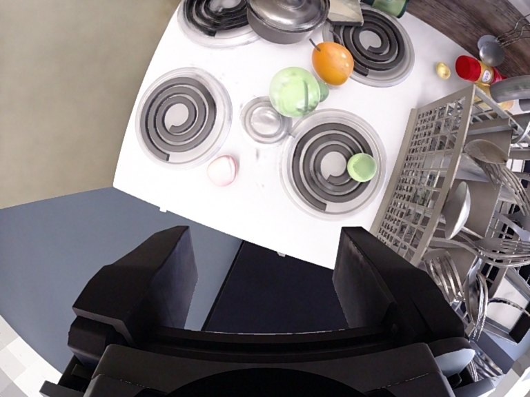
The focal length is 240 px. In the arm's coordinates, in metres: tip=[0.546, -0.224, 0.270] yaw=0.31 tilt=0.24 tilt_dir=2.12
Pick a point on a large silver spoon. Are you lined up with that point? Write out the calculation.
Large silver spoon: at (454, 216)
Where the gripper would land: (274, 193)
Error right in the picture ≈ 0.136 m
Error up in the picture ≈ 0.001 m
Picture right, in the arm's axes = (cos(yaw), sin(yaw)) = (cos(0.31), sin(0.31)) = (0.952, 0.305)
Picture up, in the arm's axes = (-sin(yaw), cos(yaw)) = (-0.305, 0.952)
Move = error right * picture right + error up * picture up = 0.136 * (0.952, 0.305) + 0.001 * (-0.305, 0.952) = (0.129, 0.042) m
Target = tip + move = (0.546, -0.224) + (0.129, 0.042) = (0.675, -0.182) m
Distance to move = sqrt(0.129^2 + 0.042^2) = 0.136 m
Lined up (within 0.02 m)? 0.136 >= 0.02, so no
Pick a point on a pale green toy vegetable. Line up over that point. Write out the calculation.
Pale green toy vegetable: at (291, 92)
Where the gripper would land: (274, 193)
Error right in the picture ≈ 0.017 m
Error up in the picture ≈ 0.101 m
Picture right, in the arm's axes = (cos(yaw), sin(yaw)) = (cos(0.31), sin(0.31)) = (0.952, 0.305)
Picture up, in the arm's axes = (-sin(yaw), cos(yaw)) = (-0.305, 0.952)
Move = error right * picture right + error up * picture up = 0.017 * (0.952, 0.305) + 0.101 * (-0.305, 0.952) = (-0.015, 0.101) m
Target = tip + move = (0.546, -0.224) + (-0.015, 0.101) = (0.531, -0.123) m
Distance to move = sqrt((-0.015)^2 + 0.101^2) = 0.102 m
Already lined up (within 0.02 m)? 0.102 >= 0.02, so no
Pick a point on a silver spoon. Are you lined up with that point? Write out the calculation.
Silver spoon: at (479, 152)
Where the gripper would land: (274, 193)
Error right in the picture ≈ 0.147 m
Error up in the picture ≈ 0.049 m
Picture right, in the arm's axes = (cos(yaw), sin(yaw)) = (cos(0.31), sin(0.31)) = (0.952, 0.305)
Picture up, in the arm's axes = (-sin(yaw), cos(yaw)) = (-0.305, 0.952)
Move = error right * picture right + error up * picture up = 0.147 * (0.952, 0.305) + 0.049 * (-0.305, 0.952) = (0.125, 0.091) m
Target = tip + move = (0.546, -0.224) + (0.125, 0.091) = (0.671, -0.133) m
Distance to move = sqrt(0.125^2 + 0.091^2) = 0.155 m
Lined up (within 0.02 m)? 0.155 >= 0.02, so no
